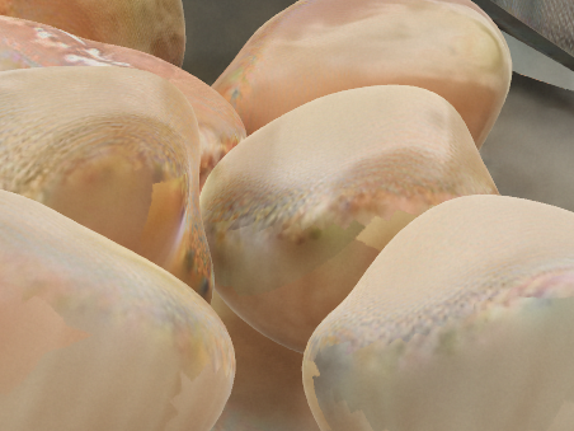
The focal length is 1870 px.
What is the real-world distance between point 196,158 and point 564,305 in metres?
0.19

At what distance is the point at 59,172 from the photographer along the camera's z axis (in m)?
0.68

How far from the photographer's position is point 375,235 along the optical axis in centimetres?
70.9

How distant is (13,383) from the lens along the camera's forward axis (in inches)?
21.12

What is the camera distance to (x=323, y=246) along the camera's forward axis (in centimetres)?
71.2

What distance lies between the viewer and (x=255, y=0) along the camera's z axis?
49.22 inches

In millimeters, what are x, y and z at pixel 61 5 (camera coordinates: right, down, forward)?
(-117, -109, 970)

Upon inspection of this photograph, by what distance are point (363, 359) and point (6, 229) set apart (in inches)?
4.96

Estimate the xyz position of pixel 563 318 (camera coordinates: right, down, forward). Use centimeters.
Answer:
(8.6, 3.2, 59.3)

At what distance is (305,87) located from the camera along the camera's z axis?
0.87 metres

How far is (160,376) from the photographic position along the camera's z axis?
553 millimetres

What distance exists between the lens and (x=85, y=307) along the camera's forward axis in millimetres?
548

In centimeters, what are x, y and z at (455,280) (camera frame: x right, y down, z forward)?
(5.5, 2.1, 61.8)

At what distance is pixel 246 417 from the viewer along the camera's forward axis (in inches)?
27.71
